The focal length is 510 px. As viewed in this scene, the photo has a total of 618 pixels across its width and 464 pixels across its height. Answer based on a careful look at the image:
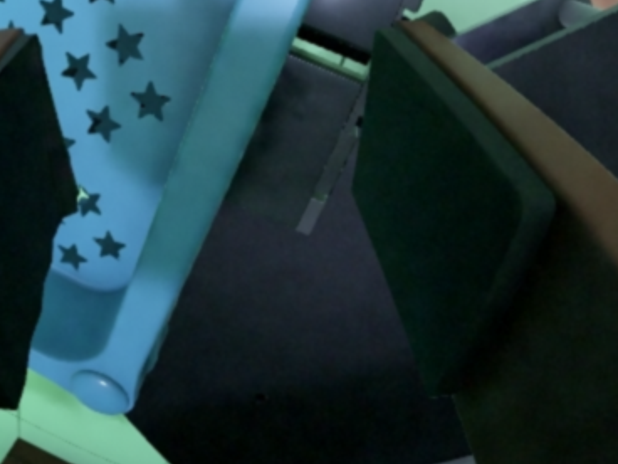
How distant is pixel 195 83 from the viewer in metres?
0.13

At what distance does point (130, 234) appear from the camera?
157 mm

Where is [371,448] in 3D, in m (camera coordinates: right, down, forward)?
(0.059, 0.184, 0.412)

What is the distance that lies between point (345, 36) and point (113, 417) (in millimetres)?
1132

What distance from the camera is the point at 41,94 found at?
0.175 feet

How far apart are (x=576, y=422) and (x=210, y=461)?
47.4 centimetres

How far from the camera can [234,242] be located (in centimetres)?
31.2

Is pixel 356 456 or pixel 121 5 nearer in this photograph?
pixel 121 5

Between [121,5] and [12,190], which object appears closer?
[12,190]

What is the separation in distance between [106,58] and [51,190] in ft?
0.27

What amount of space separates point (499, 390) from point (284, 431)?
397mm

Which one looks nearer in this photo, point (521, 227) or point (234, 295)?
point (521, 227)

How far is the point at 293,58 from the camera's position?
14.4cm

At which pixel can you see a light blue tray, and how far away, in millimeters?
[153, 185], 146 millimeters

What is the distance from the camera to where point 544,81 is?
24.6 centimetres

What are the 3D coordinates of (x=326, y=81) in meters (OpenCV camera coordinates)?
(0.006, -0.044, 0.147)

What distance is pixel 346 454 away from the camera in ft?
1.38

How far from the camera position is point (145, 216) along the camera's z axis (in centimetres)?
15.2
